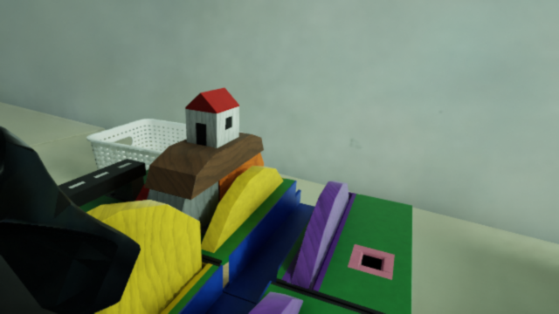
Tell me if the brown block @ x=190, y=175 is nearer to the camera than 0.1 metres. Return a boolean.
False
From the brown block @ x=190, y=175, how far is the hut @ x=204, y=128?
0.038 metres
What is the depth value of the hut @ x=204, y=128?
0.211 metres
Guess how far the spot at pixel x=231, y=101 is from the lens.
0.224 metres
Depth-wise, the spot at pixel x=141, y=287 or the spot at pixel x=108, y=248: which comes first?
The spot at pixel x=108, y=248
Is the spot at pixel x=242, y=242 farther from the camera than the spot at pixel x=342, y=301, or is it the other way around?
The spot at pixel x=242, y=242
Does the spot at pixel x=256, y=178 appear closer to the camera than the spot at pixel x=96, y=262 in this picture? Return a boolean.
False
